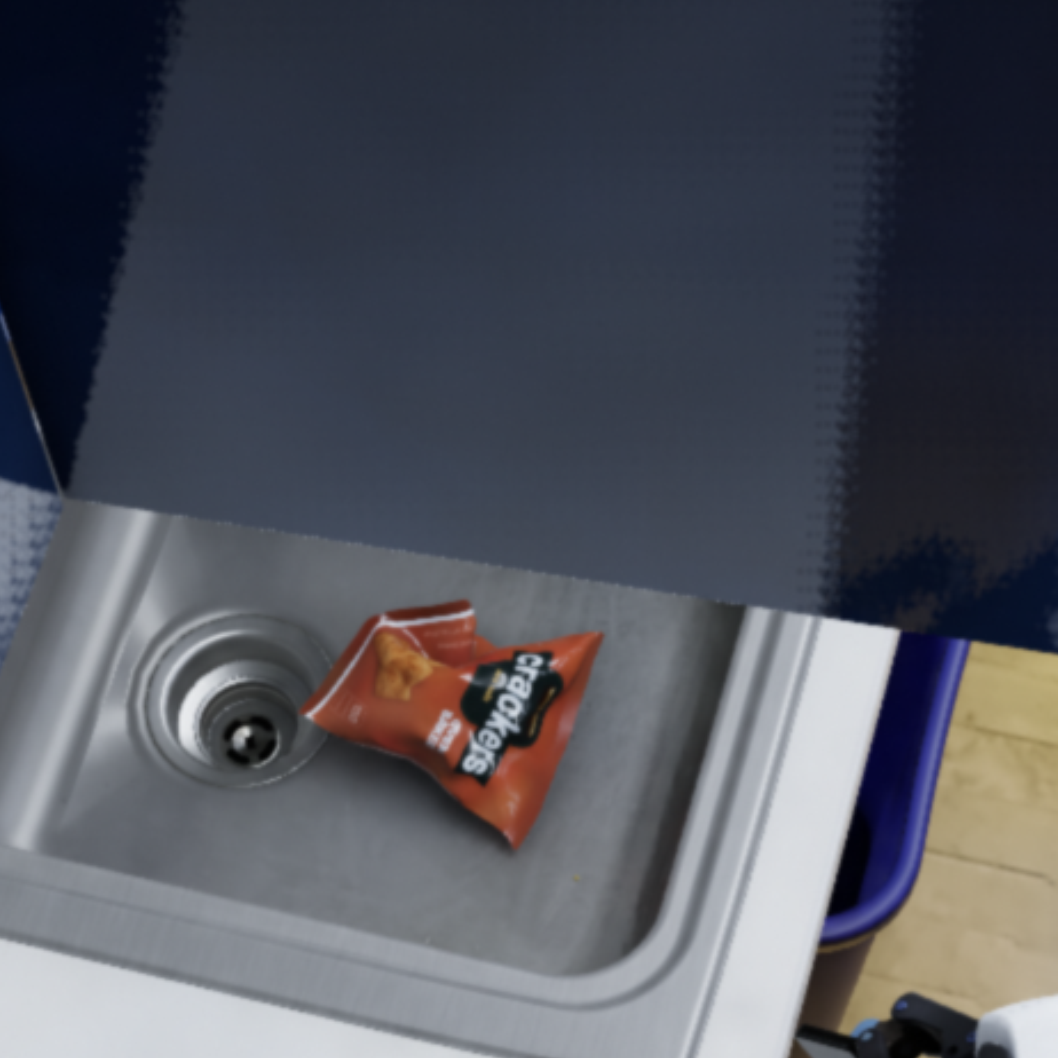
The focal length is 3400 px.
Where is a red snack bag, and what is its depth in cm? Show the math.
Pixel: (408, 697)
Edge pixels: (366, 620), (565, 745)
Size in the image = √((565 - 366)² + (745 - 620)²) = 235 px
Real size ≈ 13.4 cm
Depth = focal length × real size / size in the image = 3400 × 13.4 / 235 = 193.9 cm
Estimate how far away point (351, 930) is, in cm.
177.7
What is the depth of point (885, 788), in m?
2.625
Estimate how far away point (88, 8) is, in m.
0.961
